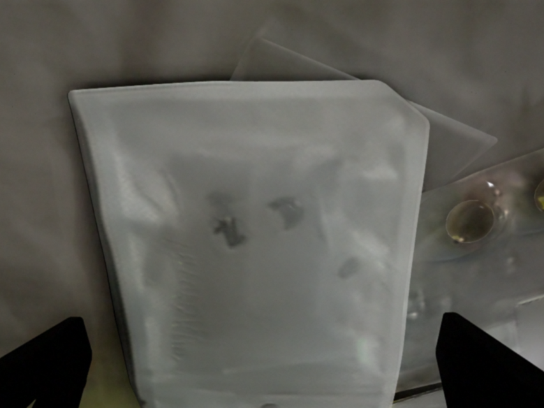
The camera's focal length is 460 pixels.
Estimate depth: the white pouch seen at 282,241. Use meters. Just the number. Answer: 0.109
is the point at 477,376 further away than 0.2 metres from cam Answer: no
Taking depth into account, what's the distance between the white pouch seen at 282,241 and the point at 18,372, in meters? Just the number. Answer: 0.059
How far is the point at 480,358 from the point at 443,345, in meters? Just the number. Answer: 0.021
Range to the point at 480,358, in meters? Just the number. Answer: 0.089
